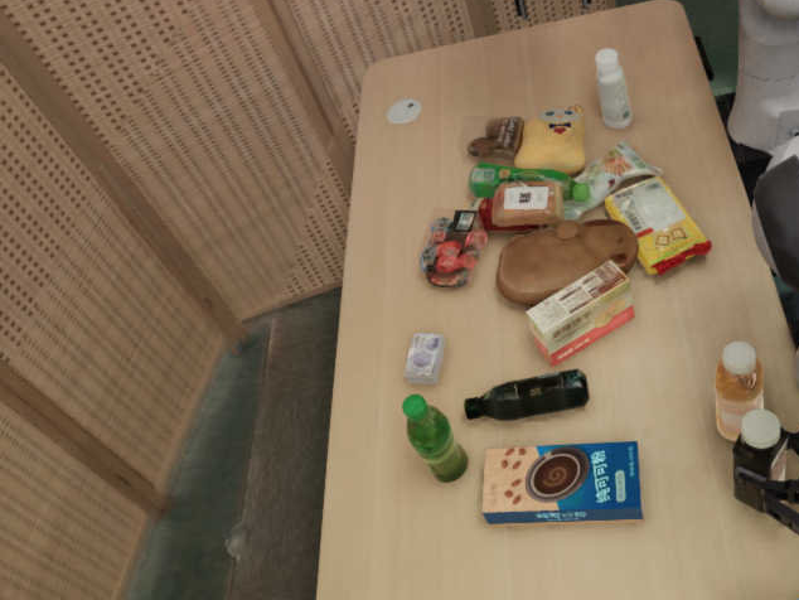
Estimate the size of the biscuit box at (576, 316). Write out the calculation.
Physical span ~ 16.2 cm
Edge pixels: (535, 341), (630, 284)
Span in pixels = sqrt((630 - 535)**2 + (341 - 284)**2) = 111 px
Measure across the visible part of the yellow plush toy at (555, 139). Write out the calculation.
Physical span ~ 11.0 cm
Edge pixels: (523, 139), (583, 139)
Span in pixels = 583 - 523 = 60 px
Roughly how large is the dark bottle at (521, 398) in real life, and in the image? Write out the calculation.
Physical span ~ 16.1 cm
Edge pixels: (477, 407), (588, 386)
Span in pixels = sqrt((588 - 477)**2 + (407 - 386)**2) = 113 px
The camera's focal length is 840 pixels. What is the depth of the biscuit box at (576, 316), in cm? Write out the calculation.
Depth = focal length * physical span / span in pixels = 840 * 16.2 / 111 = 122.6 cm
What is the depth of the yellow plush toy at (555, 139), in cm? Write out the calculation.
Depth = focal length * physical span / span in pixels = 840 * 11.0 / 60 = 154.0 cm
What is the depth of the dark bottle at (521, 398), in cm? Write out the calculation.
Depth = focal length * physical span / span in pixels = 840 * 16.1 / 113 = 119.7 cm
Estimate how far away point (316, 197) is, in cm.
219.6
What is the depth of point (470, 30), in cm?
214.1
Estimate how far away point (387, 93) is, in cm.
176.2
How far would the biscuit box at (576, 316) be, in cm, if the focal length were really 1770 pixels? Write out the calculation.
Depth = focal length * physical span / span in pixels = 1770 * 16.2 / 111 = 258.3 cm
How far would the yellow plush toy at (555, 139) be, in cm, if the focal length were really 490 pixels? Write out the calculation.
Depth = focal length * physical span / span in pixels = 490 * 11.0 / 60 = 89.8 cm
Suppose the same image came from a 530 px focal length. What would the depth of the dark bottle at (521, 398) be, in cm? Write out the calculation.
Depth = focal length * physical span / span in pixels = 530 * 16.1 / 113 = 75.5 cm
